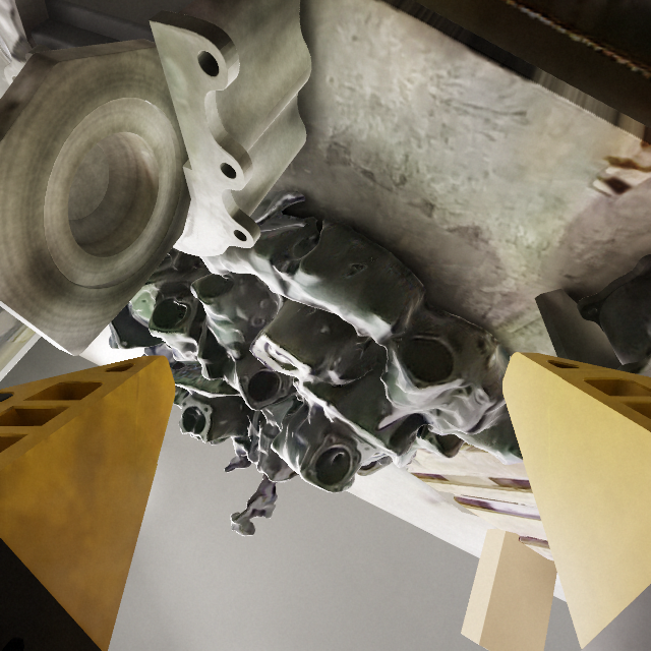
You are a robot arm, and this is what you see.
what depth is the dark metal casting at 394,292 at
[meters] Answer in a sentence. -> The dark metal casting at 394,292 sits about 0.464 m away.
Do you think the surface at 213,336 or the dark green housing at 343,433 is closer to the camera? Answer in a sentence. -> The dark green housing at 343,433 is closest.
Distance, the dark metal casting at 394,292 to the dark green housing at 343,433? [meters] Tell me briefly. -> Approximately 0.200 m.
